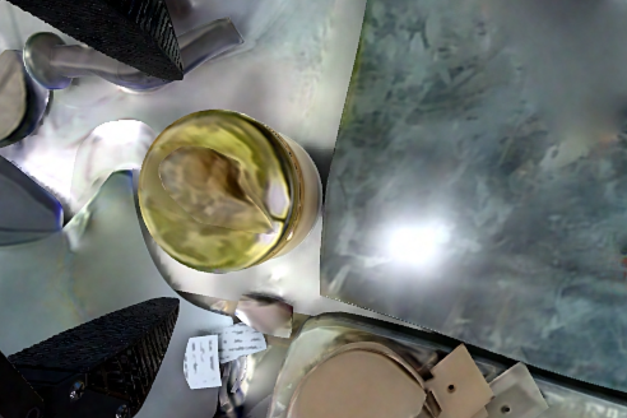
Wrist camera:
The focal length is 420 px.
I'd like the distance from the camera to the small paper labels. Tell me briefly.
It's about 0.29 m away.

Estimate the physical length of the pinkish-white chunk from the picture. Tell me briefly.
Around 0.04 m long.

Distance of the pinkish-white chunk from the lens? Tell me briefly.
Maybe 0.29 m.

